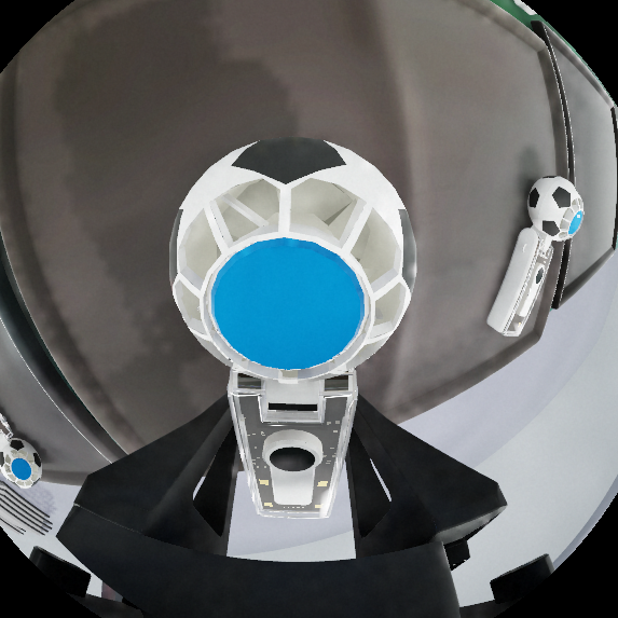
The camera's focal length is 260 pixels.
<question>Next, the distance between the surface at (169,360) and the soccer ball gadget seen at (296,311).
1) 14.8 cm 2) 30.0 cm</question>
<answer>1)</answer>
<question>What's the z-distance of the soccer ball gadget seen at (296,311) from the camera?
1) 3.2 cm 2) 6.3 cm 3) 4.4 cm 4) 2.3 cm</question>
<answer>3)</answer>
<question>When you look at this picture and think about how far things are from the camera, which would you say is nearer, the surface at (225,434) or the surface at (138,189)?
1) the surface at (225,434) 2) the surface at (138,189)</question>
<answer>1)</answer>
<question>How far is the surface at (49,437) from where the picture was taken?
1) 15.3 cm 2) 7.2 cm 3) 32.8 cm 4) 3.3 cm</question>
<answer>1)</answer>
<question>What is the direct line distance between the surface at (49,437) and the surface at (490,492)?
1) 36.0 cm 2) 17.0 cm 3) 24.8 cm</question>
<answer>1)</answer>
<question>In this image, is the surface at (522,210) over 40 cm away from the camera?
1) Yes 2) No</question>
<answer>2)</answer>
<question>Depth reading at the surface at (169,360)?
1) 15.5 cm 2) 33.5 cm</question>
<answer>1)</answer>
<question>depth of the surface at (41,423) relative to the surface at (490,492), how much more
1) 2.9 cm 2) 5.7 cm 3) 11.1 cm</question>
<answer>3)</answer>
